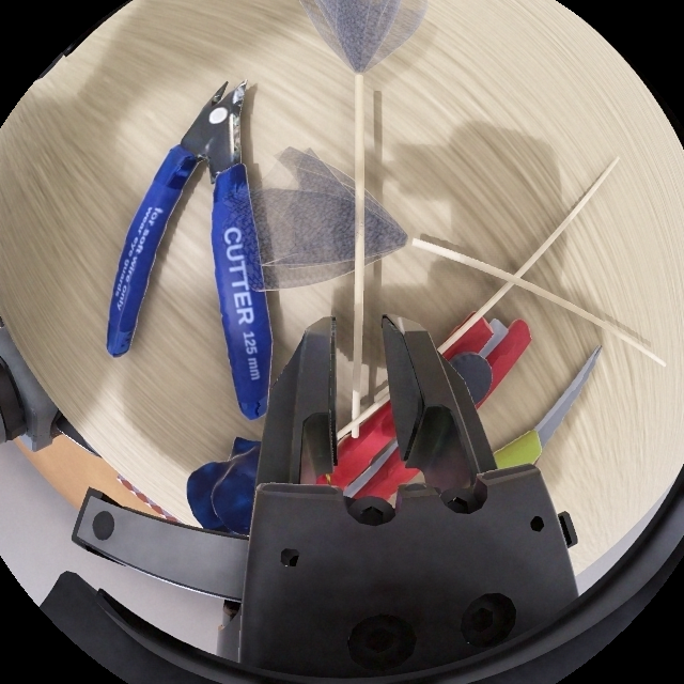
the spot at column 33, row 387 approach depth from fingertips ... 7 mm
distance, fingertips to the spot at column 149, row 199 ... 98 mm
gripper approach distance the spot at column 244, row 168 ... 17 mm
the spot at column 33, row 387 L/R of the gripper ... Left
the spot at column 244, row 168 lateral offset from jaws ... 42 mm left
